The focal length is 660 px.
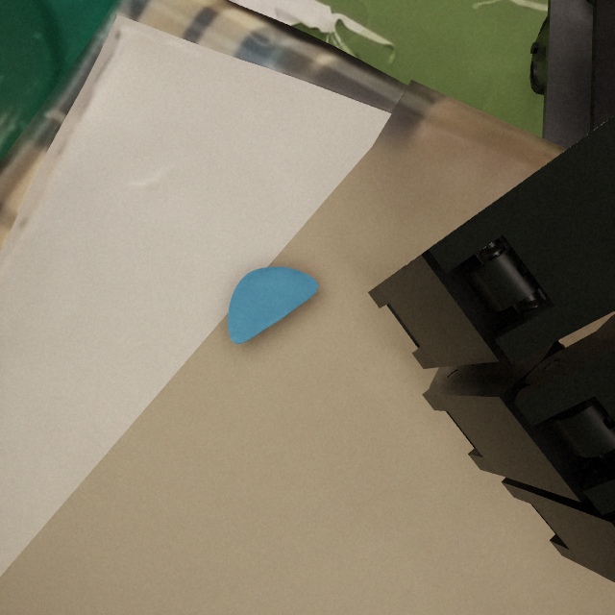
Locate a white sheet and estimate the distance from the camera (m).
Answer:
[220, 181], 0.274 m

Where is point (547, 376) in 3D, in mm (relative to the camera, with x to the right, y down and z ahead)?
(48, 14, 130)

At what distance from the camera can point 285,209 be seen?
273mm

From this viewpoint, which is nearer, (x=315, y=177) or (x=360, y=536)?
(x=360, y=536)

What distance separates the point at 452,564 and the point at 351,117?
0.186 m

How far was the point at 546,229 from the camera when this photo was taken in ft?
0.384

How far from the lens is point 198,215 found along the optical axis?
0.885 ft

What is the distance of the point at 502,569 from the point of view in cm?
24.7

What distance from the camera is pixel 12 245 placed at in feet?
0.860

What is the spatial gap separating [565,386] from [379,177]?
171 mm

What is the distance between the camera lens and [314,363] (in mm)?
260

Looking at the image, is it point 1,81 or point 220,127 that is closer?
point 220,127

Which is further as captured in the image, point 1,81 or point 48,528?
point 1,81

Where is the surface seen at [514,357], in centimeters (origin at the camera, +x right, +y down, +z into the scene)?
(4.1, 1.0, 12.9)

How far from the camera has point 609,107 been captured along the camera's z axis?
0.793 meters

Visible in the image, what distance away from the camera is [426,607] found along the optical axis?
0.243 metres

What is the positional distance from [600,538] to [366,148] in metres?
0.183

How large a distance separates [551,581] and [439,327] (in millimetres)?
146
